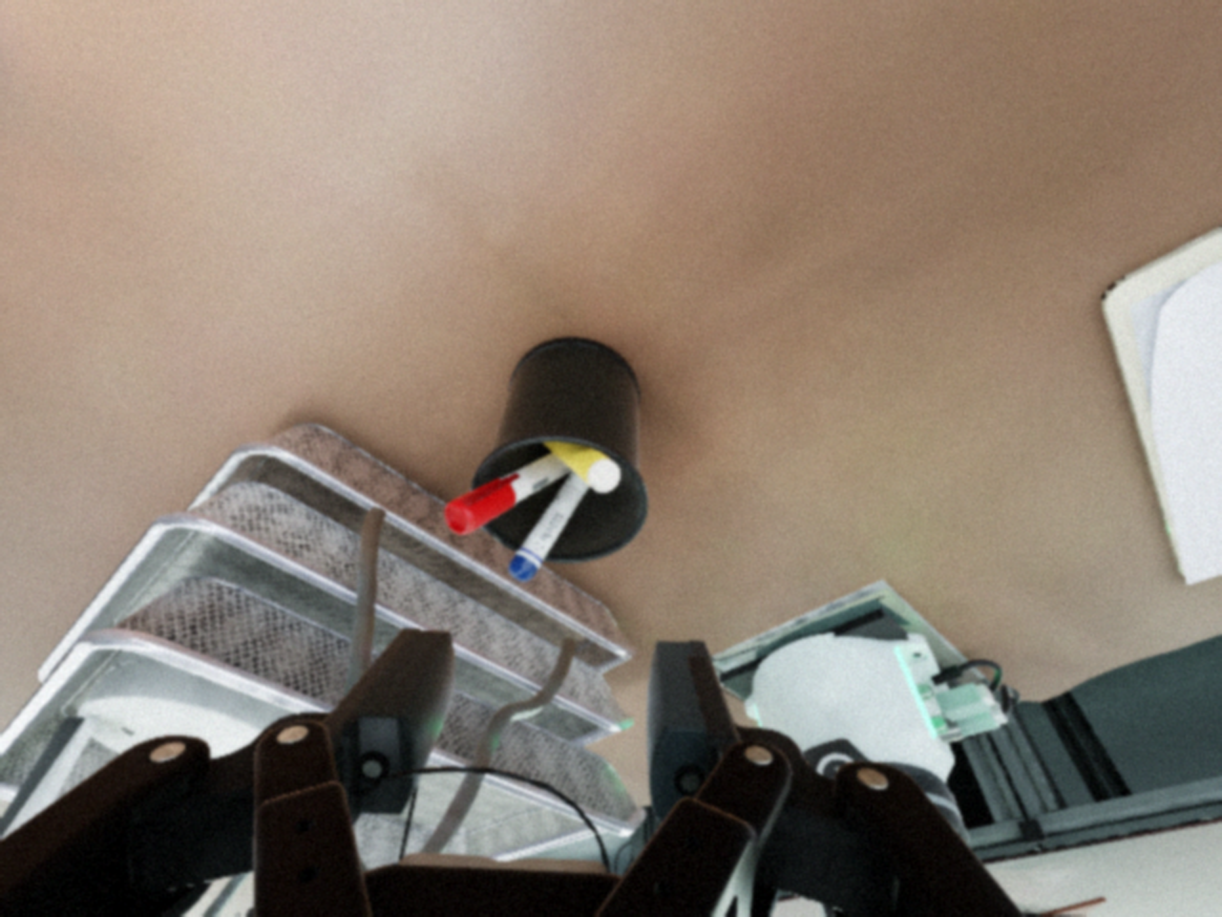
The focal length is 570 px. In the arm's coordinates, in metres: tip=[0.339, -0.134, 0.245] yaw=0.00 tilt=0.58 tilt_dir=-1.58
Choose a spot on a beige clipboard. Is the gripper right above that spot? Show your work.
Beige clipboard: at (1188, 264)
Going straight down, the gripper lands at: (595, 315)
Offset right in the image ≈ 0.306 m
Offset up in the image ≈ 0.046 m
Image right, in the arm's axes = (cos(yaw), sin(yaw)) = (cos(0.00), sin(0.00)) = (1.000, 0.000)
Image up, in the arm's axes = (-sin(yaw), cos(yaw)) = (0.000, 1.000)
Move = offset right * image right + offset up * image up = 0.306 * (1.000, 0.000) + 0.046 * (0.000, 1.000) = (0.306, 0.046) m
Goal = tip + move = (0.339, -0.134) + (0.306, 0.046) = (0.645, -0.088) m
Distance to move = sqrt(0.306^2 + 0.046^2) = 0.309 m
Lined up (within 0.02 m)? 0.309 >= 0.02, so no
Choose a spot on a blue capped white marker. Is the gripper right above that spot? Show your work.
Blue capped white marker: at (526, 558)
Going straight down, the gripper lands at: (595, 315)
Offset right in the image ≈ -0.028 m
Offset up in the image ≈ -0.083 m
Image right, in the arm's axes = (cos(yaw), sin(yaw)) = (cos(0.00), sin(0.00)) = (1.000, 0.000)
Image up, in the arm's axes = (-sin(yaw), cos(yaw)) = (0.000, 1.000)
Move = offset right * image right + offset up * image up = -0.028 * (1.000, 0.000) + (-0.083) * (0.000, 1.000) = (-0.028, -0.083) m
Goal = tip + move = (0.339, -0.134) + (-0.028, -0.083) = (0.311, -0.217) m
Distance to move = sqrt((-0.028)^2 + (-0.083)^2) = 0.088 m
Lined up (within 0.02 m)? 0.088 >= 0.02, so no
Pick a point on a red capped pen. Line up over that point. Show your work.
Red capped pen: at (526, 484)
Going straight down, the gripper lands at: (595, 315)
Offset right in the image ≈ -0.029 m
Offset up in the image ≈ -0.049 m
Image right, in the arm's axes = (cos(yaw), sin(yaw)) = (cos(0.00), sin(0.00)) = (1.000, 0.000)
Image up, in the arm's axes = (-sin(yaw), cos(yaw)) = (0.000, 1.000)
Move = offset right * image right + offset up * image up = -0.029 * (1.000, 0.000) + (-0.049) * (0.000, 1.000) = (-0.029, -0.049) m
Goal = tip + move = (0.339, -0.134) + (-0.029, -0.049) = (0.310, -0.183) m
Distance to move = sqrt((-0.029)^2 + (-0.049)^2) = 0.057 m
Lined up before moving (within 0.02 m)? 0.057 >= 0.02, so no
